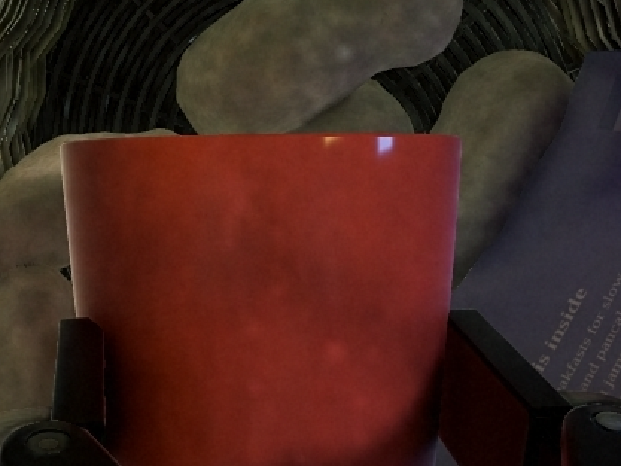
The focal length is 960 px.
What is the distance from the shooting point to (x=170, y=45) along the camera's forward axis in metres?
0.28

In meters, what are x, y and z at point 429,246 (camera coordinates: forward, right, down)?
(0.154, 0.018, 0.002)

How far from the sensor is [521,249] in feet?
0.85

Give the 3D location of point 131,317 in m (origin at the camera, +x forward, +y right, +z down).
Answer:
(0.147, -0.028, 0.013)

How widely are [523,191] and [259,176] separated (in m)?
0.15

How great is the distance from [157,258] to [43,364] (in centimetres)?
6.8

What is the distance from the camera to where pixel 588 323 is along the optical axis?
229mm

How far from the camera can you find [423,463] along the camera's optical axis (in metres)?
0.16

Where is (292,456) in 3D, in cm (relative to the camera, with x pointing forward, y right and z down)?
(14.5, -0.3, 3.3)

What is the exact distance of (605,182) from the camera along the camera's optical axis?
24.3 cm

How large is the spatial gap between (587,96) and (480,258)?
0.05 metres

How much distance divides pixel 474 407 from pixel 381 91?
0.419ft

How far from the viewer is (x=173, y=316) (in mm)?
143

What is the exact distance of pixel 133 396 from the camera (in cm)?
14.9

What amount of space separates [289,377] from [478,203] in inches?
5.35

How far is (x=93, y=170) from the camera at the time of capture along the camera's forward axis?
14.8cm

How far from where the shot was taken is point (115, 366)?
5.94 inches
